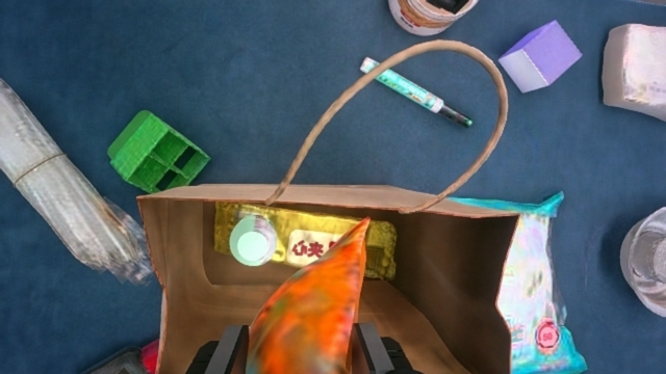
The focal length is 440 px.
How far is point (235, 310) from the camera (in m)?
0.369
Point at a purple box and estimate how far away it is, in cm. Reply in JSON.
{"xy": [546, 52], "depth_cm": 47.1}
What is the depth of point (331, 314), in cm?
14.5
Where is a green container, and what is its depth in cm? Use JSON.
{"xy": [134, 160], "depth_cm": 41.2}
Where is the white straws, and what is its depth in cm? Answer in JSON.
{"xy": [118, 252], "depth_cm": 43.2}
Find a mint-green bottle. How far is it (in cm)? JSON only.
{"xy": [239, 228], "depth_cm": 34.3}
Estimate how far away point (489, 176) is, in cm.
52.1
